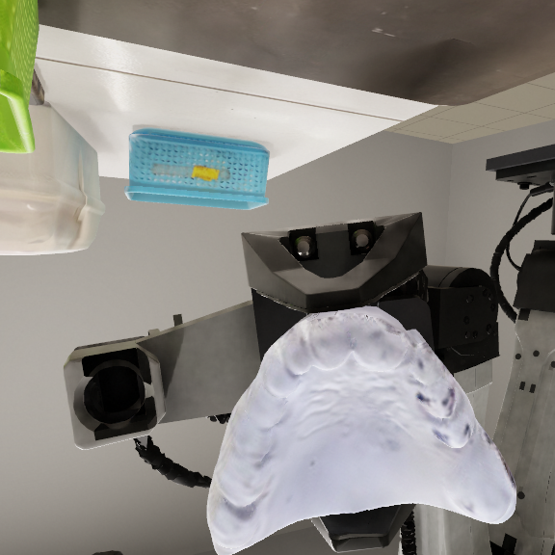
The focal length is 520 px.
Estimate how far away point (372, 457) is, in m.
0.13
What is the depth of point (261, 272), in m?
0.17
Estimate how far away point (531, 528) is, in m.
0.40
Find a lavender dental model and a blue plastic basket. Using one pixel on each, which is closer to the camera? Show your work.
Lavender dental model: pixel (387, 434), depth ~ 13.0 cm
Blue plastic basket: pixel (201, 178), depth ~ 51.2 cm
Depths: 13.0 < 51.2
Closer: lavender dental model
